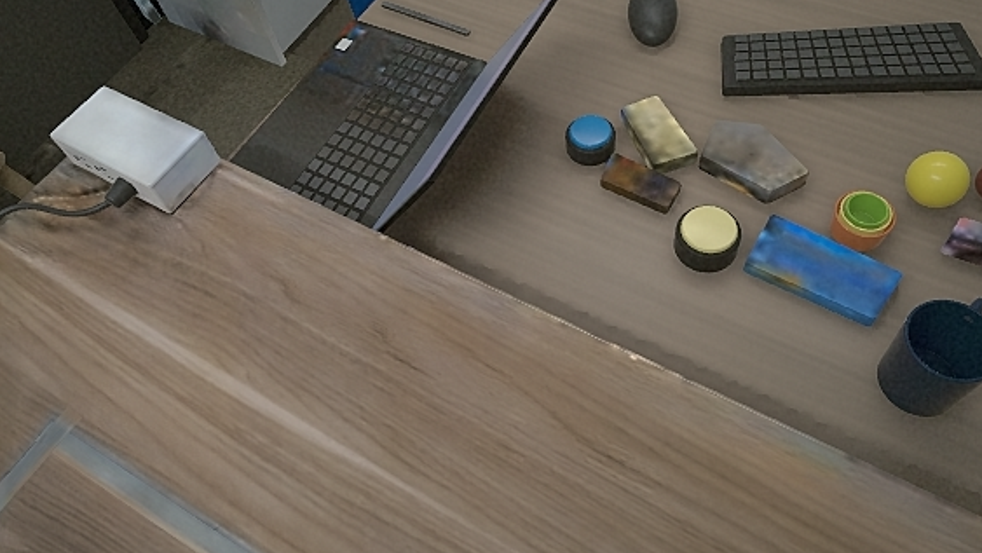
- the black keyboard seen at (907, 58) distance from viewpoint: 907 mm
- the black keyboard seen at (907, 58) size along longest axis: 291 mm
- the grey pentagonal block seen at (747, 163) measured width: 76 mm
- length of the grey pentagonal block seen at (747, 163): 114 mm
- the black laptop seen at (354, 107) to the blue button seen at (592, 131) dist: 300 mm
